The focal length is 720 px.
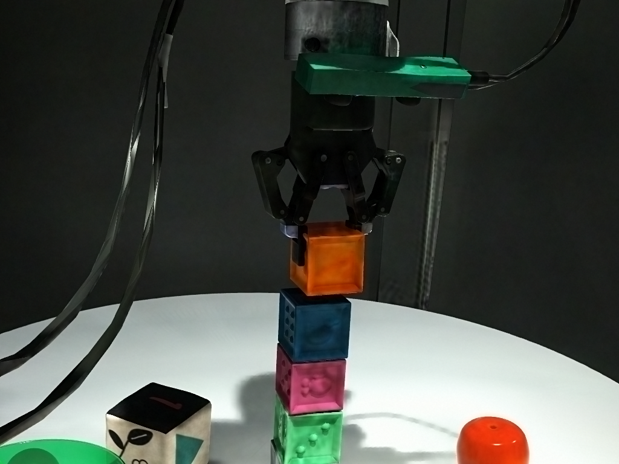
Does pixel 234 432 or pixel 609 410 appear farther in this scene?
pixel 609 410

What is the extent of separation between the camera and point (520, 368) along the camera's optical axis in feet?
3.512

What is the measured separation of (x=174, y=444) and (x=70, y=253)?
2.494ft

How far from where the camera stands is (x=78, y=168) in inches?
52.15

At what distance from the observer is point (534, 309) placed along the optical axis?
1.432 metres

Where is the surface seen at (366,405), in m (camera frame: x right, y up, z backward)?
(0.073, -0.224, -0.927)

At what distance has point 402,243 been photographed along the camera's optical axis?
4.571 feet

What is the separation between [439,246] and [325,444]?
0.749 metres

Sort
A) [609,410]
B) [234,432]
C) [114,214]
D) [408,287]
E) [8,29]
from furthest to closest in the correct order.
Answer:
[408,287] > [8,29] > [609,410] > [234,432] > [114,214]

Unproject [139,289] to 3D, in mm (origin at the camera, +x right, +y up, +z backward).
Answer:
(-329, -110, -1389)

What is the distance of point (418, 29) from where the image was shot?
129.9 centimetres

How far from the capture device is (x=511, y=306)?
4.672ft

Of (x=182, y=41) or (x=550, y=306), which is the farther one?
(x=550, y=306)

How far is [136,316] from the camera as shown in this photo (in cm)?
119.6

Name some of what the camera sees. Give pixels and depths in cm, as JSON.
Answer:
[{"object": "blue cube", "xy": [321, 330], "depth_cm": 65.4}]

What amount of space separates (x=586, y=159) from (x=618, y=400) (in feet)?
1.791

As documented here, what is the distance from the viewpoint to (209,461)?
0.780 meters

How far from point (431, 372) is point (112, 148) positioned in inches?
27.72
